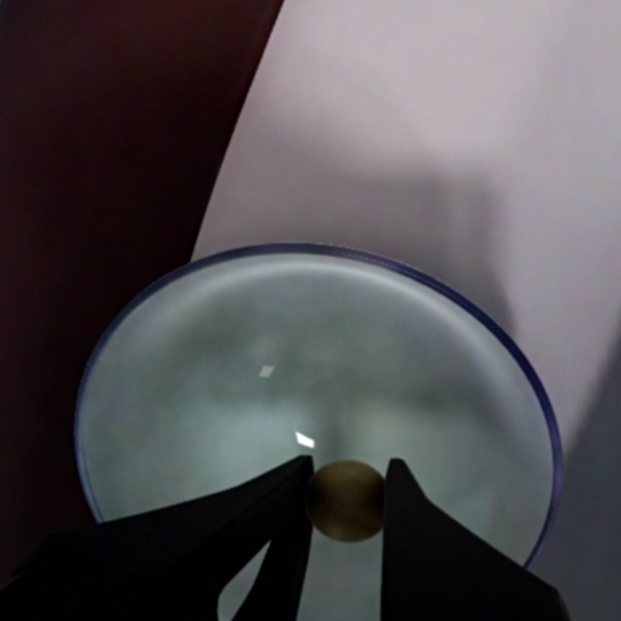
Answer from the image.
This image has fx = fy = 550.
Operator: Please compare the brown ball at x=342, y=488 and the point at x=147, y=74 and say which is nearer to the camera.
Robot: brown ball at x=342, y=488
Operator: Using depth, how far is the brown ball at x=342, y=488 from the point at x=276, y=334? (Unit: cm) A rough figure will do. Number only.
Robot: 9
Operator: For this image, determine the depth of the point at x=481, y=488. (Unit: cm) A rough figure will do. Number only.
Robot: 18
Operator: Depth of the point at x=186, y=218 from the viewer? (Unit: cm) A rough figure will do. Number only.
Robot: 21
